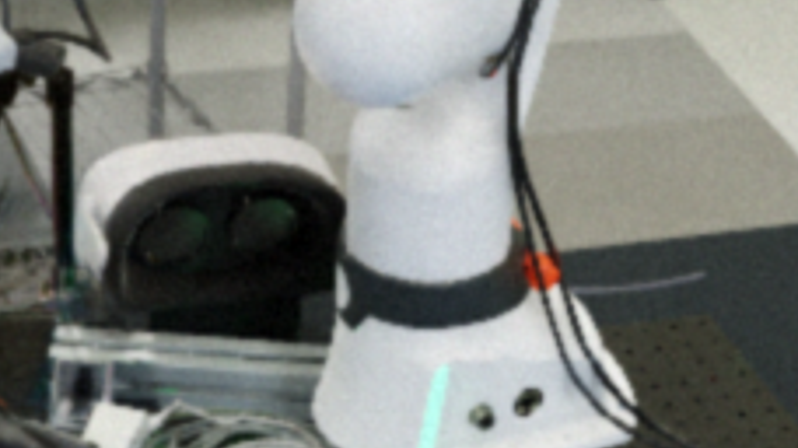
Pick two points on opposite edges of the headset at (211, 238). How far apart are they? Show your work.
Real span ≈ 12.5 cm
Endpoints: (199, 136), (219, 304)
Span in the image = √((219 − 199)² + (304 − 136)²) = 169 px
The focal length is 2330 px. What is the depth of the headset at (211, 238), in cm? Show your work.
Depth = focal length × real span / span in the image = 2330 × 12.5 / 169 = 172.3 cm
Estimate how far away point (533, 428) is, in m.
1.594
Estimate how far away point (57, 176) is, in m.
1.766
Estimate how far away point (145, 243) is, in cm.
168.5
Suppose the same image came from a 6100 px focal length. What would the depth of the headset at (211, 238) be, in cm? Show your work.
Depth = focal length × real span / span in the image = 6100 × 12.5 / 169 = 451.2 cm
